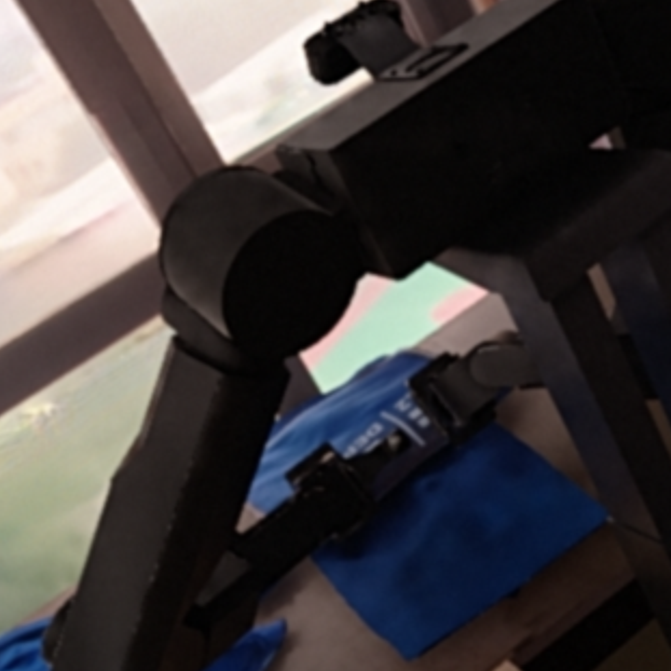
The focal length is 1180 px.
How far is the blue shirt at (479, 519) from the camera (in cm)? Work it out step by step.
Real size ~ 28.4 cm
Edges: (361, 618), (549, 462)
Apparent size = sqrt((549 - 361)**2 + (618 - 462)**2) = 244 px
Distance = focal length * real size / apparent size = 1180 * 28.4 / 244 = 137.3 cm
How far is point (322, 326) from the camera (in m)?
0.912
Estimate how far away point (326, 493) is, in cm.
120.4
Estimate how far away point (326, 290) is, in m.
0.898
